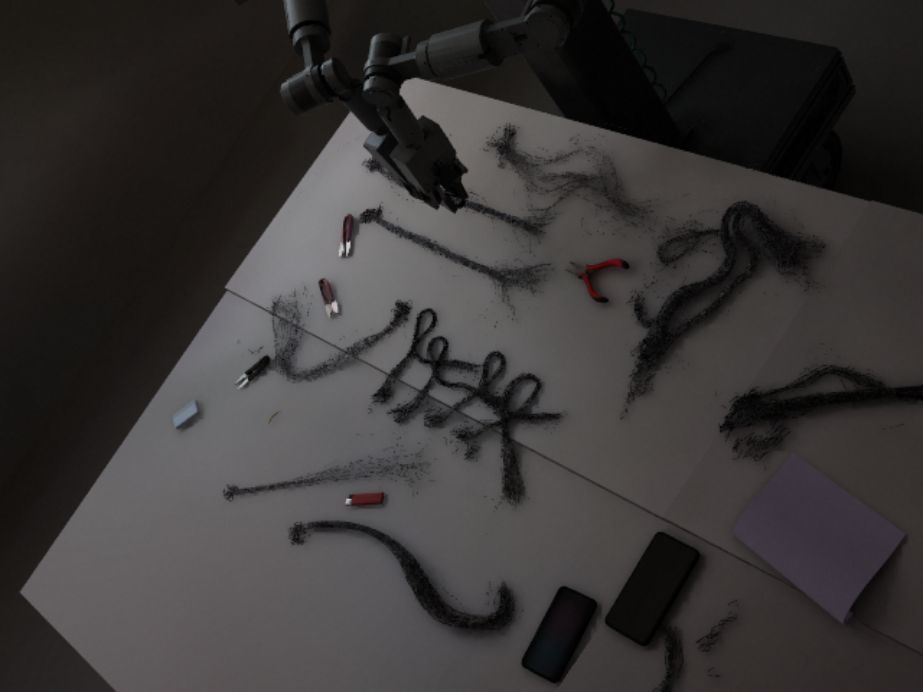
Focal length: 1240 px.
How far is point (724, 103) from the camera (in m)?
2.601
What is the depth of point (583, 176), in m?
2.276
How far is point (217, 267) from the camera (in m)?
3.908
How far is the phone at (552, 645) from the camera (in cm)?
182.0
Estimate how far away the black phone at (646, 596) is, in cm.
180.4
